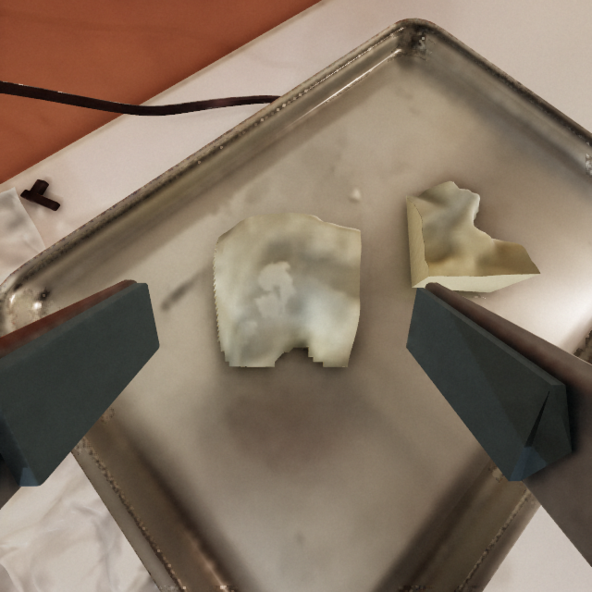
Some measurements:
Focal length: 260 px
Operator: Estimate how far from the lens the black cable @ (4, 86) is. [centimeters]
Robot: It's roughly 10.8 centimeters from the lens.
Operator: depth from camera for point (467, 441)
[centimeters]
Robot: Point (467, 441) sits about 12.8 centimeters away.
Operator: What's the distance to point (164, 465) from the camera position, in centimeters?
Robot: Roughly 12.1 centimeters.
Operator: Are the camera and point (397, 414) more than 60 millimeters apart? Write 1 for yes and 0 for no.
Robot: 1
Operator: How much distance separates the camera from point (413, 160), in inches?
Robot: Looks like 6.8 inches.
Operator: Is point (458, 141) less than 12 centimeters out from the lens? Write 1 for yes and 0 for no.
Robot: 0
